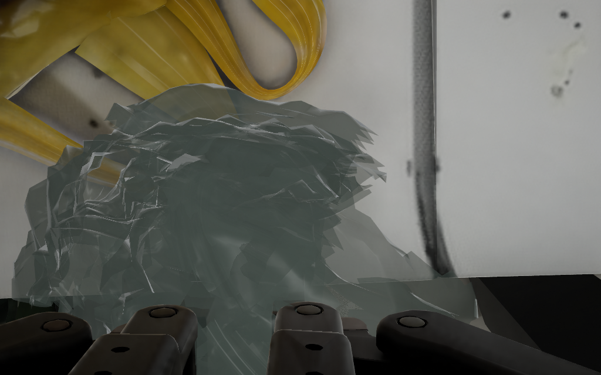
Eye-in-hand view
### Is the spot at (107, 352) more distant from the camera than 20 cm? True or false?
False.

